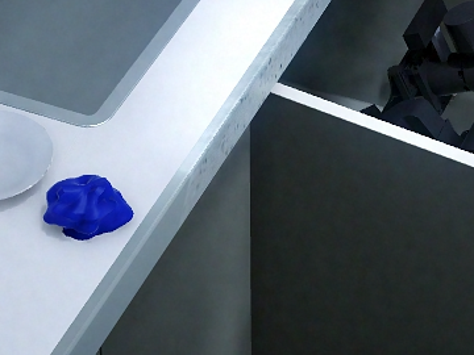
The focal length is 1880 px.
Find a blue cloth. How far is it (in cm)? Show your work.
Location: (90, 201)
Opposite edges: (43, 219), (122, 194)
Size in pixels = √((122 − 43)² + (219 − 194)²) = 83 px
Actual size ≈ 7.8 cm
Depth = focal length × actual size ÷ size in pixels = 1880 × 7.8 ÷ 83 = 176.7 cm
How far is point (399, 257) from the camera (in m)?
2.047
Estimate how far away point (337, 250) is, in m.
2.096
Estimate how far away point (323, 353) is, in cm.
221.4
